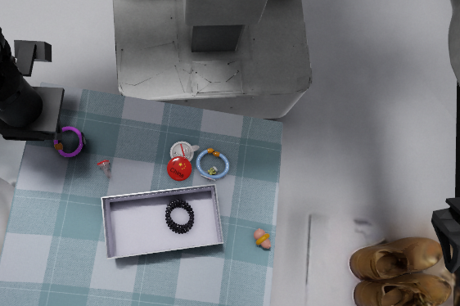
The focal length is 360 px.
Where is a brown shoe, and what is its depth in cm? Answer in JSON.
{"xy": [422, 297], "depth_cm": 103.6}
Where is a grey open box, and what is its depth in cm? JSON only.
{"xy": [128, 233], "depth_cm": 62.4}
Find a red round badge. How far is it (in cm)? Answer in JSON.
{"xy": [176, 164], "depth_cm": 64.4}
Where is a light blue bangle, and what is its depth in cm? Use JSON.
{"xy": [218, 154], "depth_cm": 65.7}
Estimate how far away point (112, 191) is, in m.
0.635
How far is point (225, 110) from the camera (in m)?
0.996
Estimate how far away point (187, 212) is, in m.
0.641
